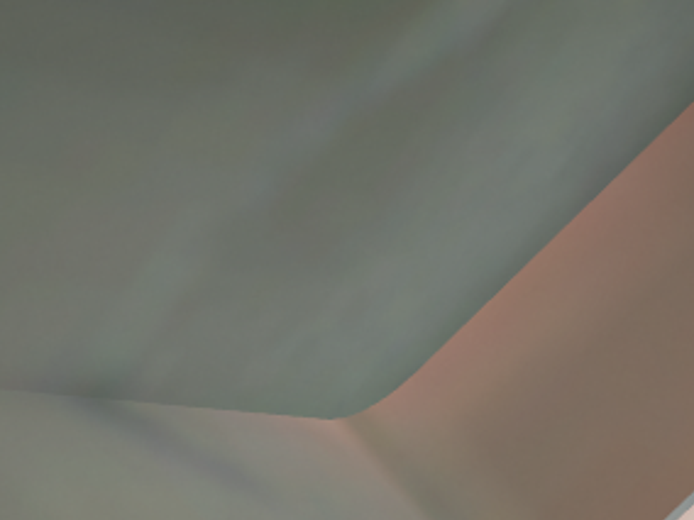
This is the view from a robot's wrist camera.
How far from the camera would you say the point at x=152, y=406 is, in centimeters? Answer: 16.1 cm, roughly.
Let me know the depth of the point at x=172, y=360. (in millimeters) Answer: The depth is 159 mm.
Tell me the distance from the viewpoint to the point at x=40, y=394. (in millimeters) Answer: It's roughly 149 mm from the lens.
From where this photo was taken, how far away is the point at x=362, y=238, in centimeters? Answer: Somewhere near 16.6 cm.
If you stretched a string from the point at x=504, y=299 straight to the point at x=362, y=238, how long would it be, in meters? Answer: About 0.032 m apart.
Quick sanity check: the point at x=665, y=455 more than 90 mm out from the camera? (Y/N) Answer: Y
